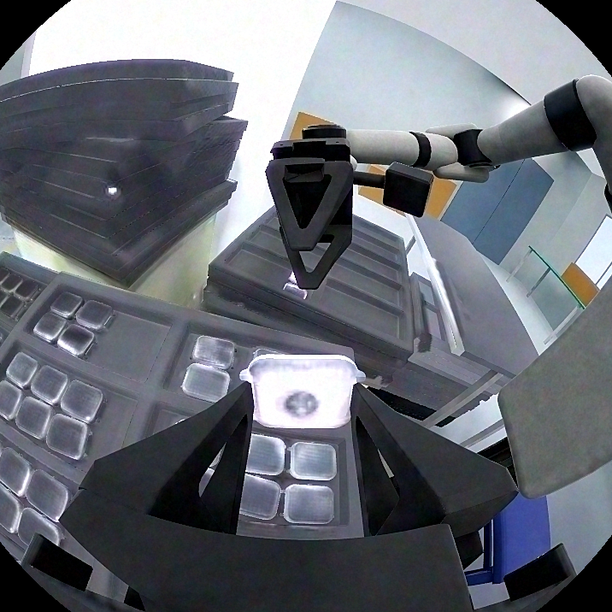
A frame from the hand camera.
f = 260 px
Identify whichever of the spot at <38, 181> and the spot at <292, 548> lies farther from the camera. spot at <38, 181>
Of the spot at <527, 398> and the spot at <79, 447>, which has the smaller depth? spot at <79, 447>
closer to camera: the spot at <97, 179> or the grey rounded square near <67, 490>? grey rounded square near <67, 490>
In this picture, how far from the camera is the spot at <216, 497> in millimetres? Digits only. 73
